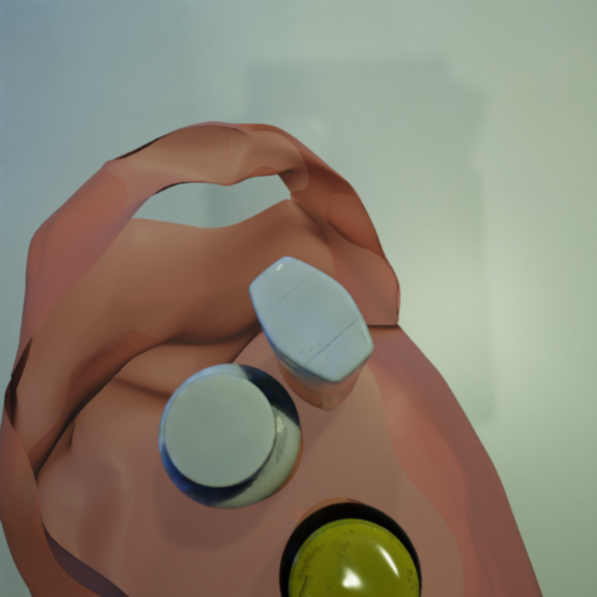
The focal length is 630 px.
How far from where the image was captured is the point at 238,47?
38.3 cm

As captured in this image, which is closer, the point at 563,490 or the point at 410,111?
the point at 563,490

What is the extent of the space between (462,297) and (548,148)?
0.339ft

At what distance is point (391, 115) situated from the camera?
36.8 cm

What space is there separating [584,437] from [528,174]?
14.5 centimetres

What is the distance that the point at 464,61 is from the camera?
37.6cm

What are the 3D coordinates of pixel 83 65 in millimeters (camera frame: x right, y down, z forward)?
(-130, -141, 383)

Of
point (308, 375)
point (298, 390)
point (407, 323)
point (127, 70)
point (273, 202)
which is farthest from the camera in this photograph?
point (127, 70)

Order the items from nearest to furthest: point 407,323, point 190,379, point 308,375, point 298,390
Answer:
point 308,375, point 190,379, point 298,390, point 407,323

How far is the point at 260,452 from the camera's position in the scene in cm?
21.9

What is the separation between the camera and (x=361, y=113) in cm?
36.9

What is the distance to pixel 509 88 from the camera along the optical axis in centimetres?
37.0

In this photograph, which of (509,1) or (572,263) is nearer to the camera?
(572,263)

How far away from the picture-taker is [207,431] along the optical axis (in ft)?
0.727

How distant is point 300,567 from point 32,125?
11.80 inches

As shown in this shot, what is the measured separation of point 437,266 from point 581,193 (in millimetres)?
92

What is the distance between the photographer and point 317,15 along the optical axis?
1.273 ft

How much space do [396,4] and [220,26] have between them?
0.109m

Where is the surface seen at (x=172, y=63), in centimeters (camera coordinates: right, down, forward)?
(-7.6, -14.2, 38.2)

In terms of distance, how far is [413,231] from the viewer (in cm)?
34.7

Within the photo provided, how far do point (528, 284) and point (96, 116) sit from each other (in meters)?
0.264

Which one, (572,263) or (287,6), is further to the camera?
(287,6)

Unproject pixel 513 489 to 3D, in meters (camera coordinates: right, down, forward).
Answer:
(0.105, 0.093, 0.309)
